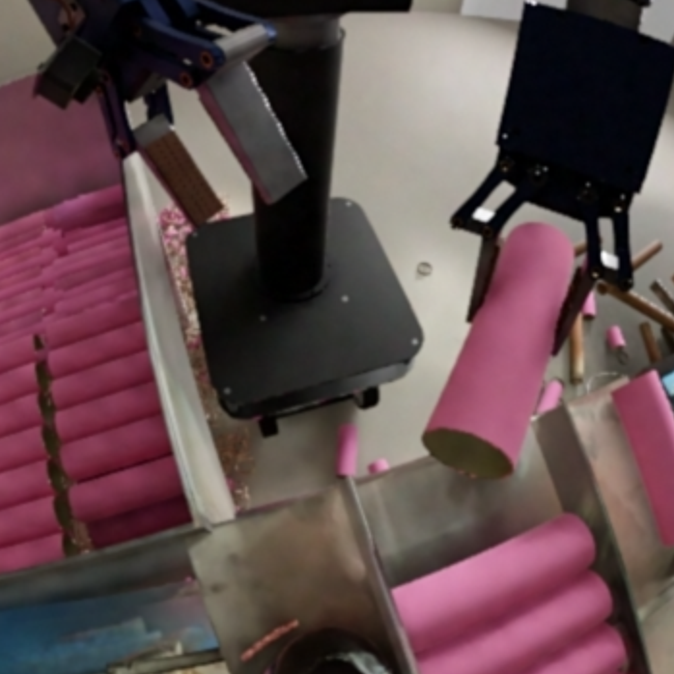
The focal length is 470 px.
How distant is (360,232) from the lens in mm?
1192

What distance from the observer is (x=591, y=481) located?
0.328 m

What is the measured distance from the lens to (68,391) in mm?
591

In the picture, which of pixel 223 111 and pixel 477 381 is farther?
pixel 477 381

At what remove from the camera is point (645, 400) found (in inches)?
14.68

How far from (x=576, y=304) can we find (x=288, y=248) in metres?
0.738

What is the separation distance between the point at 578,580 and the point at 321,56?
691mm

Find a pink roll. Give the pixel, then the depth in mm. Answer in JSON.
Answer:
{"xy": [499, 342], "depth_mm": 243}

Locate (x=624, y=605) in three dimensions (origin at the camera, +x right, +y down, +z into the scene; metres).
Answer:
(0.240, 0.225, 0.295)

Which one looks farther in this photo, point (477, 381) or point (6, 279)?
point (6, 279)

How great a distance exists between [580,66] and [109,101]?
237 mm

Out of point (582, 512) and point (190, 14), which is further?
point (582, 512)

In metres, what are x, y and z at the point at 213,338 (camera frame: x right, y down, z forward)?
(-0.271, 0.004, 1.003)

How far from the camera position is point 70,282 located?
0.737m

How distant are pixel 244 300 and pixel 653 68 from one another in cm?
97.0

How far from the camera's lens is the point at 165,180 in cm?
23.0

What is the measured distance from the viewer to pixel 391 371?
110.2 cm

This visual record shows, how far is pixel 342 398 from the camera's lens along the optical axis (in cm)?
134.9
